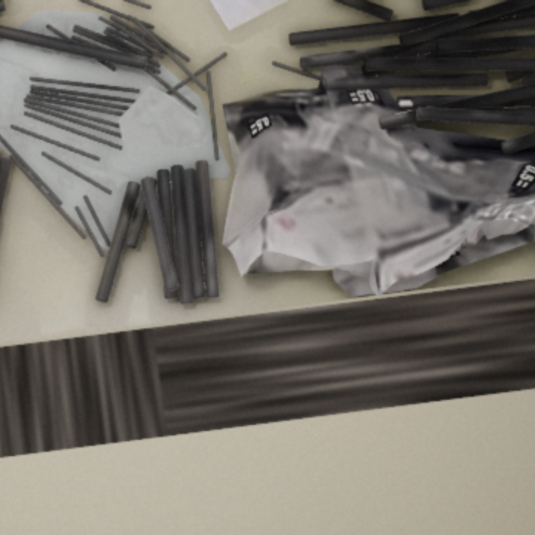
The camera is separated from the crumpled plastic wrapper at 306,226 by 1.7 m.
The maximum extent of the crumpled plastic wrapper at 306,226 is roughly 0.1 m.
